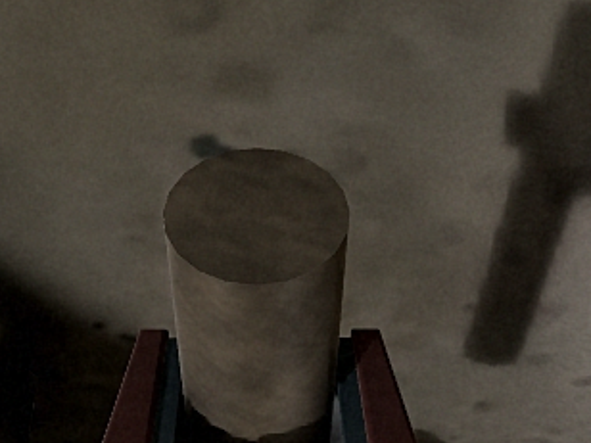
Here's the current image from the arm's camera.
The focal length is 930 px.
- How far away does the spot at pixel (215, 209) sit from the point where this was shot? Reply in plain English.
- Measured from the camera, the spot at pixel (215, 209) is 4.1 in away.
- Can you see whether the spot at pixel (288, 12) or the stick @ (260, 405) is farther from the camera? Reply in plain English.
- Comparing the stick @ (260, 405) and the spot at pixel (288, 12), the more distant object is the spot at pixel (288, 12).
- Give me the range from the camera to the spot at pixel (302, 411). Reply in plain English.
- The camera sees the spot at pixel (302, 411) at a depth of 4.7 in.
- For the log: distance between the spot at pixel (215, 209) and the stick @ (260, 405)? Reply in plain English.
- The straight-line distance between the spot at pixel (215, 209) and the stick @ (260, 405) is 1.1 in.
